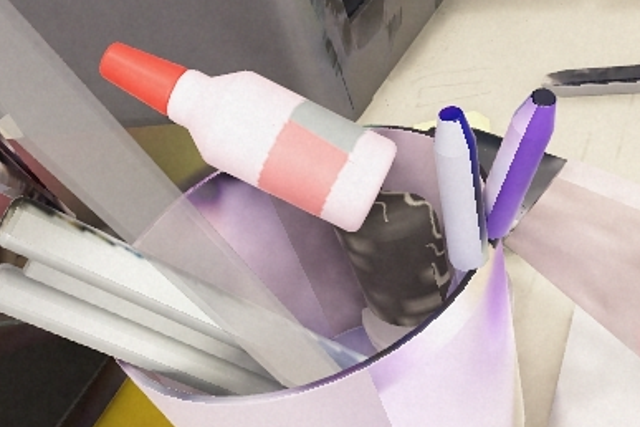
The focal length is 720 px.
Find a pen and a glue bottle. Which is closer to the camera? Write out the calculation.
Pen: pixel (530, 131), depth ~ 14.5 cm
Glue bottle: pixel (291, 134), depth ~ 21.8 cm
Depths: 14.5 < 21.8
Closer: pen
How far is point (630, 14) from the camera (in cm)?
46.0
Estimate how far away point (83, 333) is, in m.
0.175
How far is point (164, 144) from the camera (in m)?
0.439
